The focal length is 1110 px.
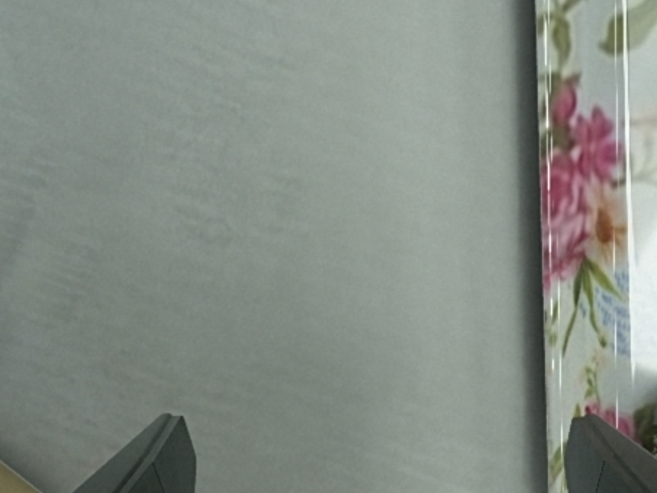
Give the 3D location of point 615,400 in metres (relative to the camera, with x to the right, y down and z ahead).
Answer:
(0.064, 0.034, 0.244)

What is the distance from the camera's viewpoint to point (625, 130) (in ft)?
0.765

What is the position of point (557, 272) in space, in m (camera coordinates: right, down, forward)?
(0.047, 0.005, 0.229)

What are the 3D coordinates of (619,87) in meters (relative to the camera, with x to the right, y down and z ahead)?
(0.061, -0.033, 0.231)

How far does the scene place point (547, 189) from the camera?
225 mm

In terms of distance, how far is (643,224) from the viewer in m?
0.237

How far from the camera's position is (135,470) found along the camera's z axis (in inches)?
4.69

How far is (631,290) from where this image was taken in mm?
240

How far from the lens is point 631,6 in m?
0.228

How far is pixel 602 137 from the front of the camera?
23.1cm

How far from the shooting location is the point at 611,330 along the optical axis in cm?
24.1

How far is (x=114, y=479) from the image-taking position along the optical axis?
0.378 feet
